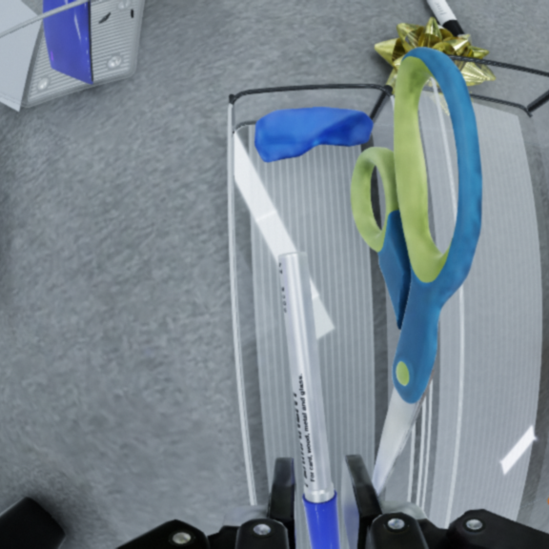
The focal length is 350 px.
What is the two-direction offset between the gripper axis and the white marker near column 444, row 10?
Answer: right by 8.8 centimetres, then up by 24.8 centimetres
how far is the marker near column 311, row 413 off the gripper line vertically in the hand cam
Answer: up by 1.5 centimetres
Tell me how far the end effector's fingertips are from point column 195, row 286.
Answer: 10.3 centimetres
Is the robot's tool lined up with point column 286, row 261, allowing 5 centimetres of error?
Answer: no
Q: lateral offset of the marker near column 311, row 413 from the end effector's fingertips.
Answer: left by 0.2 centimetres
